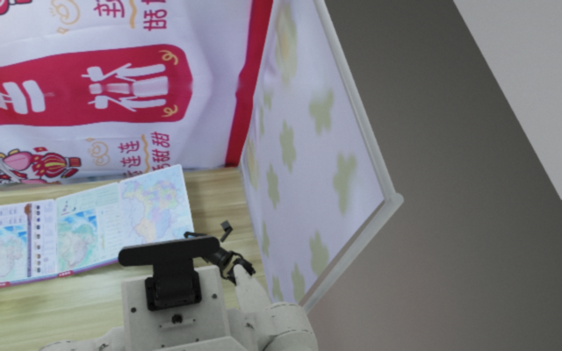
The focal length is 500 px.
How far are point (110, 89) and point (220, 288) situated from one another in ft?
2.436

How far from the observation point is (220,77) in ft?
4.772

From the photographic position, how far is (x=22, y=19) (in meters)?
1.130

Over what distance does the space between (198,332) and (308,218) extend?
43.3 centimetres

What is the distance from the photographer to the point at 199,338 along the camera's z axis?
35.50 inches

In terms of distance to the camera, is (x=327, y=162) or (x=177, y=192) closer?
(x=327, y=162)

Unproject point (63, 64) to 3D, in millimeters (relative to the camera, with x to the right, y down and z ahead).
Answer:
(-557, -284, 1282)

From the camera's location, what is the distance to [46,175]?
166.7 cm

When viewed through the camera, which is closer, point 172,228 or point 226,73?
point 226,73

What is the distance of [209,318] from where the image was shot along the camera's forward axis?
922mm

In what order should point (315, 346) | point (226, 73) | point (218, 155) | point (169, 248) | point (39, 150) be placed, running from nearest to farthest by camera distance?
1. point (169, 248)
2. point (315, 346)
3. point (226, 73)
4. point (39, 150)
5. point (218, 155)

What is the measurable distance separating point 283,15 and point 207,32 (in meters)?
0.199

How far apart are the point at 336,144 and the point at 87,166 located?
40.03 inches

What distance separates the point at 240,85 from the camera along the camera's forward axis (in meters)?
1.496

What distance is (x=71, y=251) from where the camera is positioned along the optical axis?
158.7 cm

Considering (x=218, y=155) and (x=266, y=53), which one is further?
(x=218, y=155)

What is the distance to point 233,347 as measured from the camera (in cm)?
83.3

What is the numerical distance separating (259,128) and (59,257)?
2.472 ft

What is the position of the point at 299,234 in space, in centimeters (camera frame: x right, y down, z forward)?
(4.8, 15.7, 132.7)

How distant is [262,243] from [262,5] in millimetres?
828

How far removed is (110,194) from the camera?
166.3 centimetres

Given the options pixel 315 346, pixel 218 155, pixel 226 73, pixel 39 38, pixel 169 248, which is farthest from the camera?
pixel 218 155

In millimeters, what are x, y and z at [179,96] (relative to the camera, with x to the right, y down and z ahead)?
(-302, -234, 1493)
